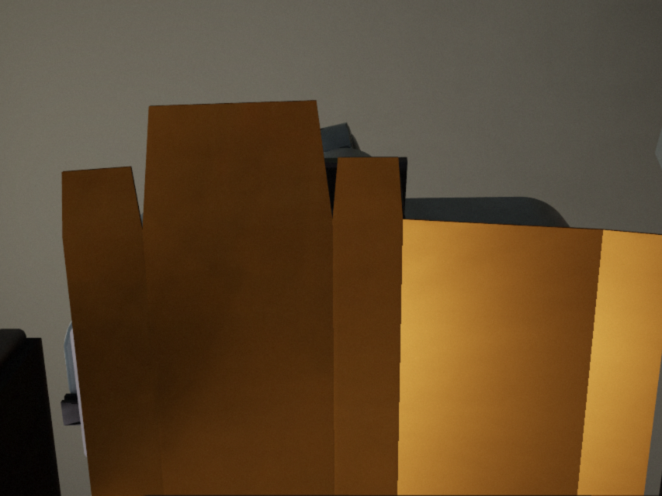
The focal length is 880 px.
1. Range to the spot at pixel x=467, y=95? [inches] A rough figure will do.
The spot at pixel x=467, y=95 sits about 72 inches away.
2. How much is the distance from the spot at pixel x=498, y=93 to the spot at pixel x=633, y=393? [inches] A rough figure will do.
That's roughly 69 inches.
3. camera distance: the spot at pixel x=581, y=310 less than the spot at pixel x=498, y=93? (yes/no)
yes
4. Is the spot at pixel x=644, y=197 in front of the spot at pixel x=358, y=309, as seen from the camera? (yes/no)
no
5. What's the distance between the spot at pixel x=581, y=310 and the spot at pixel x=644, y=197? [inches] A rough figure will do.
Straight line: 70 inches.
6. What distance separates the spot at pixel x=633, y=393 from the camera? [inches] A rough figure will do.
It's 5 inches away.
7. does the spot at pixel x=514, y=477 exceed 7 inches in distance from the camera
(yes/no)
no
